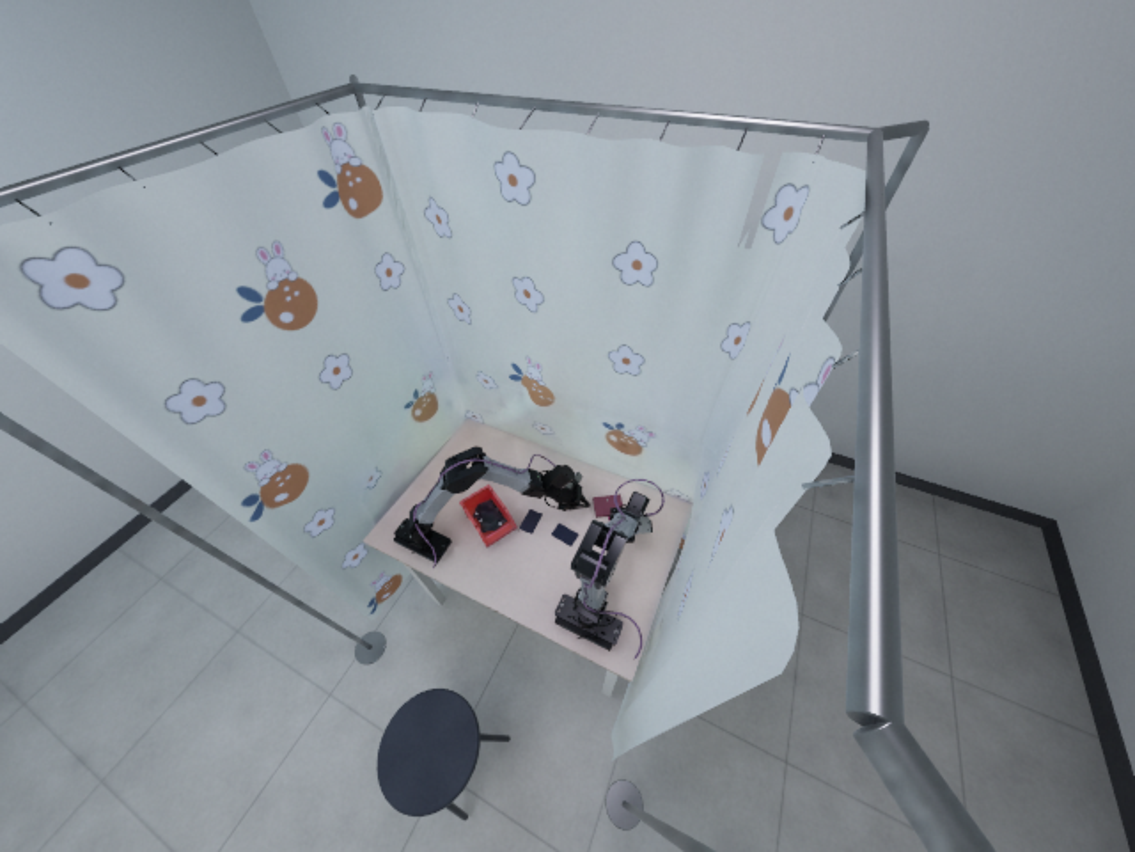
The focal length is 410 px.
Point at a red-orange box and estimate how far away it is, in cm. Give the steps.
Location: (490, 536)
Endpoints: (473, 492), (503, 537)
Span in the image = √((503 − 473)² + (537 − 492)²) = 54 px
Physical span ≈ 19.4 cm
Distance = focal length × physical span / span in the image = 410 × 19.4 / 54 = 147.3 cm
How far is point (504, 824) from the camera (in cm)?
151.7
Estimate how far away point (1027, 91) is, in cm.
122.4
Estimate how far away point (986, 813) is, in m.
1.501
